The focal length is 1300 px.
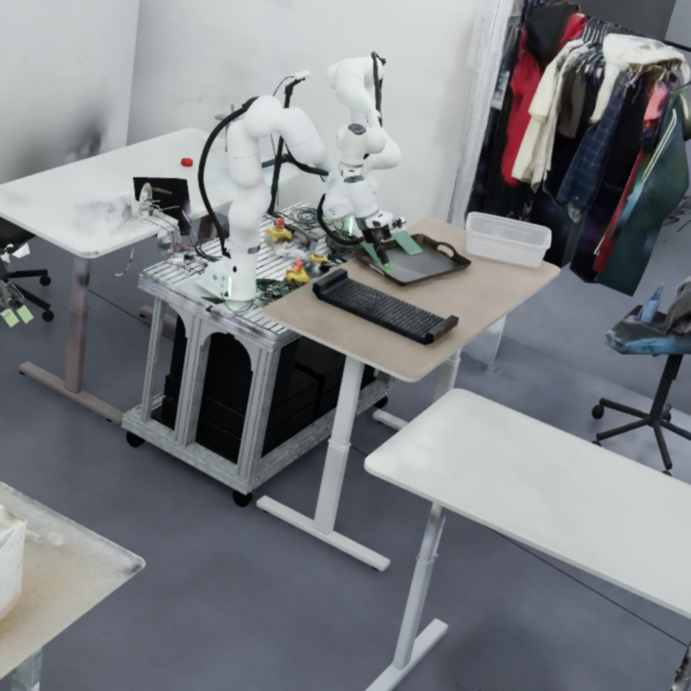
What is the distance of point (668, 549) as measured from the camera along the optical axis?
3.51 meters

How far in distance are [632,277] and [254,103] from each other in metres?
2.39

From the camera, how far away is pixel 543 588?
4.71m

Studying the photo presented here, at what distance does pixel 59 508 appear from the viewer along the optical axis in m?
4.66

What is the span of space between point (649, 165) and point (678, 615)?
6.744 ft

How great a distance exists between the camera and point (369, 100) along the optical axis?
16.024 feet

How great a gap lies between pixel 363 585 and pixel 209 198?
1657 millimetres

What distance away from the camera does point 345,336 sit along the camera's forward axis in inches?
167.45

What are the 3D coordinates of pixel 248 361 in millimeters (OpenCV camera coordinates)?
(-349, 57, 4677)

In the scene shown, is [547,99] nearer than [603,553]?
No

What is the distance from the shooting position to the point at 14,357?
216.28 inches

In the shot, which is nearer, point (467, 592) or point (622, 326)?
point (467, 592)

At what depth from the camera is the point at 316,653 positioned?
13.851ft

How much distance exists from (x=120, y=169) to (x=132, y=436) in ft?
3.58

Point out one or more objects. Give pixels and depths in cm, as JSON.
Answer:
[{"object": "black pcb rack", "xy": [427, 325], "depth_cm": 437.9}, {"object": "emergency stop button", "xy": [279, 237], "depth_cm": 504.1}, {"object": "dark tray", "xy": [407, 269], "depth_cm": 477.9}]

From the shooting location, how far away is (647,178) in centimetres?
579.2

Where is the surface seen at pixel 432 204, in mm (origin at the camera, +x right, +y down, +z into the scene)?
(450, -730, 6727)
